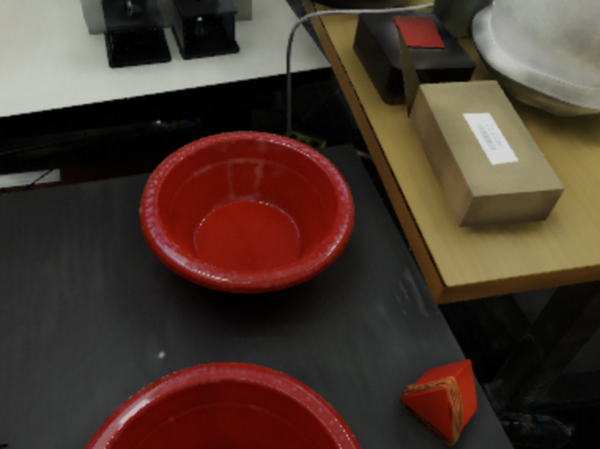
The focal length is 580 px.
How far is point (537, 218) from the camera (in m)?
0.523
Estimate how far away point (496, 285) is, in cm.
48.5
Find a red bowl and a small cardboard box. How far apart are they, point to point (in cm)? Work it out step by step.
Red bowl: at (255, 211), depth ≈ 54.3 cm
Small cardboard box: at (484, 133), depth ≈ 54.2 cm
Difference across the image ≈ 22.4 cm
Depth difference = 54.3 - 54.2 = 0.1 cm
Distance = √(difference across the image² + depth difference²) = √(22.4² + 0.1²) = 22.4 cm
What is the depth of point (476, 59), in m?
0.711
